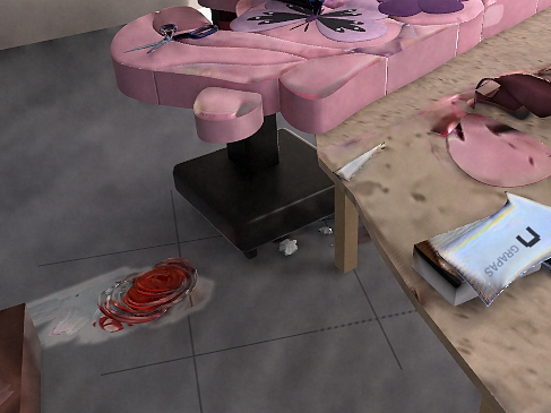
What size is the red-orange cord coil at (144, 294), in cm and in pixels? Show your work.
Real span ≈ 35.6 cm
Edges: (109, 318), (192, 264)
Apparent span = √((192 - 109)² + (318 - 264)²) = 99 px
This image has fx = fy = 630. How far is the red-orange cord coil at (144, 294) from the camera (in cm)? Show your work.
Depth = focal length · real span / apparent span = 630 · 35.6 / 99 = 226.5 cm
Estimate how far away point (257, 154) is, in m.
2.48
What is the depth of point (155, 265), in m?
2.35
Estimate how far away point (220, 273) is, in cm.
235.7
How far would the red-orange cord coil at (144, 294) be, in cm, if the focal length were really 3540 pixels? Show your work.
Depth = focal length · real span / apparent span = 3540 · 35.6 / 99 = 1273.0 cm
